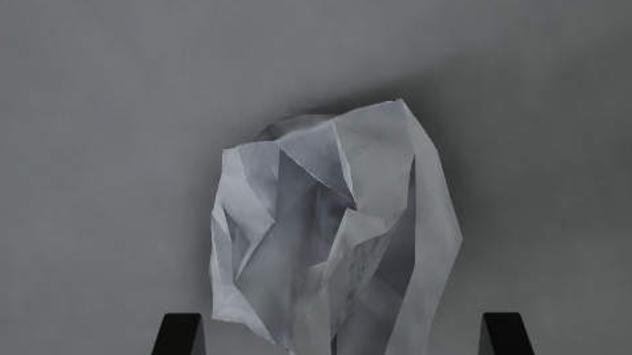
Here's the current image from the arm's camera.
**Tell me the distance between point (x=484, y=349) and the white crumpled paper seen at (x=298, y=262).
A: 2.3 inches
B: 3.8 inches**
A

**What's the depth to point (x=607, y=23)?
A: 4.0 inches
B: 7.8 inches
C: 2.1 inches
D: 1.1 inches**
B

**Which has the larger depth value, point (x=606, y=245) or the white crumpled paper seen at (x=298, y=262)?
A: point (x=606, y=245)
B: the white crumpled paper seen at (x=298, y=262)**
A

**Nearer to camera: point (x=623, y=221), or point (x=484, y=349)?
A: point (x=484, y=349)
B: point (x=623, y=221)**
A

**closest to cam between point (x=402, y=158) and point (x=289, y=3)?
A: point (x=289, y=3)
B: point (x=402, y=158)**
B

**Depth to point (x=261, y=282), please.
A: 3.1 inches
B: 10.6 inches
C: 4.6 inches
D: 7.0 inches**
D

**How far apart, point to point, are point (x=623, y=221) and point (x=402, y=158)?
A: 6.6 inches
B: 3.7 inches
C: 11.8 inches
D: 21.1 inches**
B

